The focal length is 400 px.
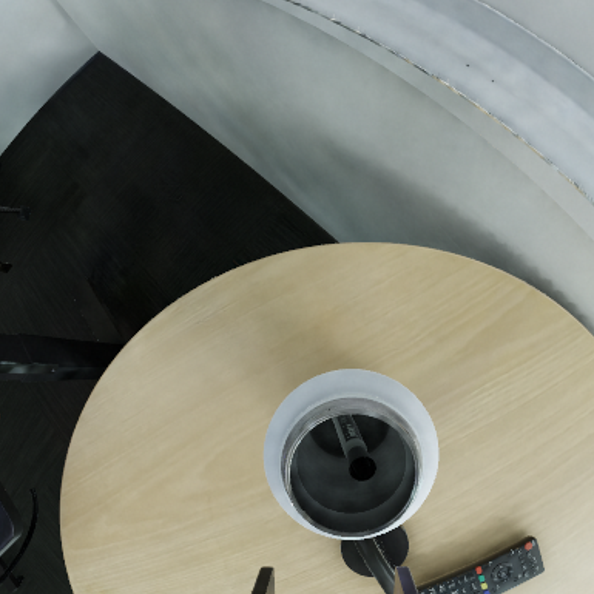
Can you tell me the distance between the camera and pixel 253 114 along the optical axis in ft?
2.419

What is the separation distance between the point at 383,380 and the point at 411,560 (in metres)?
0.287

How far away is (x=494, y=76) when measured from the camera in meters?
0.201

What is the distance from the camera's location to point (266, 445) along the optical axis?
0.624 feet

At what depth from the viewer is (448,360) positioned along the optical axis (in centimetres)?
37.7

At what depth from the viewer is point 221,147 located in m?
1.205

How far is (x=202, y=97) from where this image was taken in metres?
0.903

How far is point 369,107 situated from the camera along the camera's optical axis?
416 mm

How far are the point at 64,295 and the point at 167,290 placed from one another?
1.298ft

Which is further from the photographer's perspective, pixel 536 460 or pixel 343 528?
pixel 536 460

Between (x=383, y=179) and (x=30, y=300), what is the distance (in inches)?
49.30

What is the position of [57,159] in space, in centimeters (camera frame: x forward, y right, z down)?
(130.0, -91.3, -53.3)

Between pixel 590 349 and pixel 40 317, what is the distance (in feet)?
4.763

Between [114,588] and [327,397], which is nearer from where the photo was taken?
[327,397]

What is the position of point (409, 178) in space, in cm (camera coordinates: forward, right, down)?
(48.3, 14.0, -15.2)

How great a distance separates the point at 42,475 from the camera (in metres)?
1.088

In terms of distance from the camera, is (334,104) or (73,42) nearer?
(334,104)
